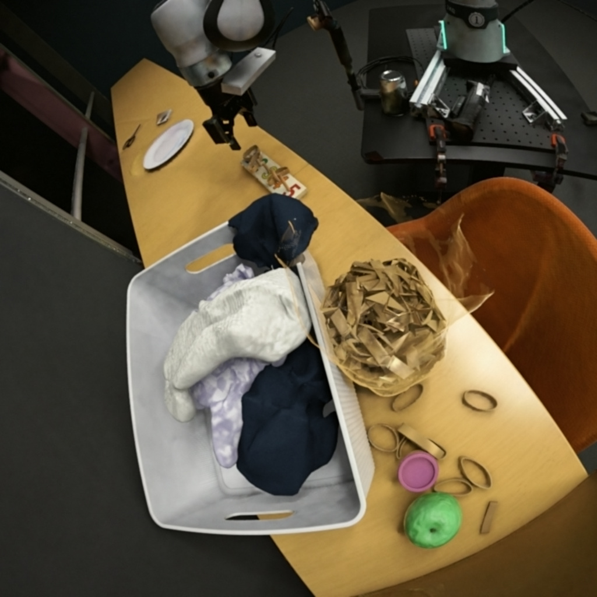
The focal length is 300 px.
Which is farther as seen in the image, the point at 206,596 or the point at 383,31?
the point at 383,31

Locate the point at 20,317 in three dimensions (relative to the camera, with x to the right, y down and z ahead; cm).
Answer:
(-41.3, 2.8, 30.3)

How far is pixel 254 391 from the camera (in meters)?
0.318

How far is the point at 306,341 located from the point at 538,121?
634 millimetres

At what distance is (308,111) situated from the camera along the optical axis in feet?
5.839

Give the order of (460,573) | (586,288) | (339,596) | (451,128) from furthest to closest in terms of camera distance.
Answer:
(451,128) → (586,288) → (339,596) → (460,573)

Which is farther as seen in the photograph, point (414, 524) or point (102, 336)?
point (102, 336)

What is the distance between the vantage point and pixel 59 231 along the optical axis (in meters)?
0.496

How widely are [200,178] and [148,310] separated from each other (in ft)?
1.401

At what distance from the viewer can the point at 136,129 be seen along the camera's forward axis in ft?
3.617

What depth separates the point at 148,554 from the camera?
0.783ft

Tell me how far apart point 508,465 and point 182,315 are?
1.970 ft

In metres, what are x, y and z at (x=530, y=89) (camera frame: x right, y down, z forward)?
(0.499, -0.450, 0.385)

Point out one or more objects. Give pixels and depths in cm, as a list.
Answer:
- brown ring (432, 448): 31.8 cm
- white plate (173, 140): 87.0 cm
- green apple (436, 512): 26.1 cm

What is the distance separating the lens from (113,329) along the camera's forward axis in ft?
1.650

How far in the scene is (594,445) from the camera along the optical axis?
64.6cm

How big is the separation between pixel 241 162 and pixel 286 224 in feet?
1.363

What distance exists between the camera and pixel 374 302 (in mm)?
293
